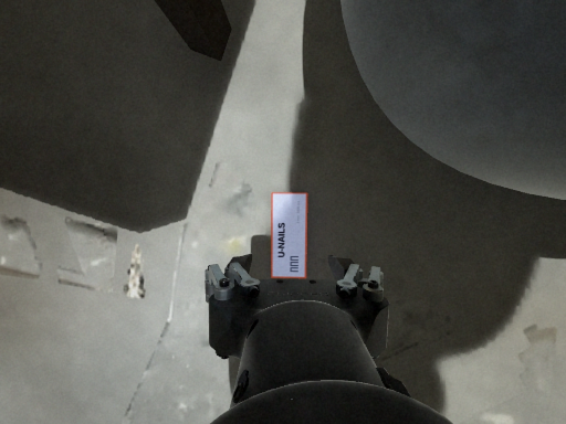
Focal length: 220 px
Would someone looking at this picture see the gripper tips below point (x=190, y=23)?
yes

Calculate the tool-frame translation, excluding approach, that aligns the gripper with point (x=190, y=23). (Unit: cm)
9.6 cm to the left, then 22.8 cm up

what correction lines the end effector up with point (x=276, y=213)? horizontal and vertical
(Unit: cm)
1.4 cm to the left, then 4.0 cm up

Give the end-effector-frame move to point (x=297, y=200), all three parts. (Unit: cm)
1.1 cm to the right, then 5.6 cm up, then 3.6 cm forward

